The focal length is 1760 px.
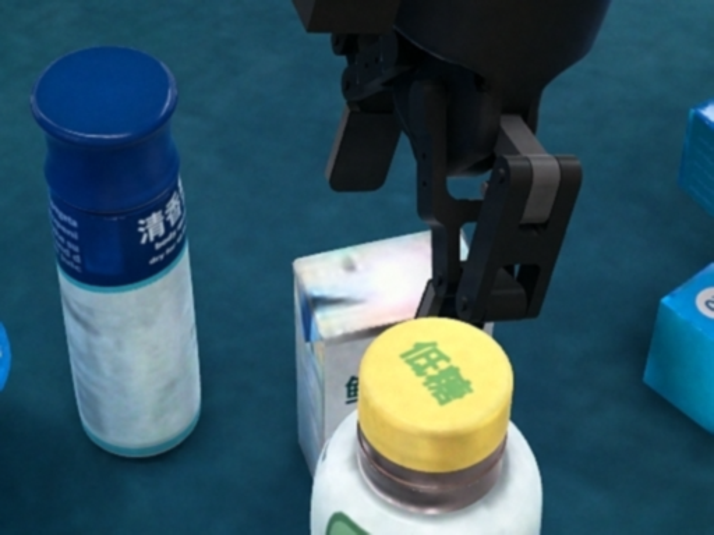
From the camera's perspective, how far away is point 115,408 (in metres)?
0.68

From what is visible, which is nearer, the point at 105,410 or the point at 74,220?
the point at 74,220

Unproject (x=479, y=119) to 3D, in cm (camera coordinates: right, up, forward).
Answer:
(3.7, 4.5, 53.6)

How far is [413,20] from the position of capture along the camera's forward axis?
52.4 cm

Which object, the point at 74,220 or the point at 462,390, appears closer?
the point at 462,390

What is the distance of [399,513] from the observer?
468 mm

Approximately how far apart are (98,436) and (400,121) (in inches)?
7.76

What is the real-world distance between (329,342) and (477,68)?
13.0 centimetres

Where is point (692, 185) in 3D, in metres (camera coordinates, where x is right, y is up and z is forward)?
(0.140, 0.034, 0.734)

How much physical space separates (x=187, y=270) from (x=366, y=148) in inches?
3.17

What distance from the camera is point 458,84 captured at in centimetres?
54.7

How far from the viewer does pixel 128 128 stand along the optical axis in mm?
579

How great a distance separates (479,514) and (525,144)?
0.12 m

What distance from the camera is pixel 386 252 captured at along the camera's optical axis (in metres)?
0.64

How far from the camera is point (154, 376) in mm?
667

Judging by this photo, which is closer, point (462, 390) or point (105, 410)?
point (462, 390)

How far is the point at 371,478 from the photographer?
0.47 metres

